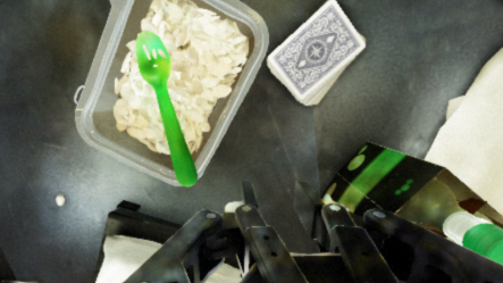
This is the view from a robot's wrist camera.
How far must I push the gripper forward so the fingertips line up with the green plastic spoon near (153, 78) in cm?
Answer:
10.0
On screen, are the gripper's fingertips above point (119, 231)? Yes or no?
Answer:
yes
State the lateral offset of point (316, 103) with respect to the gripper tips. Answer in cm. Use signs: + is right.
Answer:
7.8
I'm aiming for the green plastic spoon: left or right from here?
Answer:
left
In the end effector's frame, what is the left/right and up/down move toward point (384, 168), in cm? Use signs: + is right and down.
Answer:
13.2, 1.2
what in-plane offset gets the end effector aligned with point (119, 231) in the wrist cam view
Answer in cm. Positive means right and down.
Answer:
-16.9, 11.2
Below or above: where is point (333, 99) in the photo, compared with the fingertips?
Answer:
above
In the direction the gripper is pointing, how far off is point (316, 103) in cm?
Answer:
14.5
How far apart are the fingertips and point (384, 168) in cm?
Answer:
15.6
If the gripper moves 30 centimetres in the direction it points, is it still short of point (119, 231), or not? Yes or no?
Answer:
no
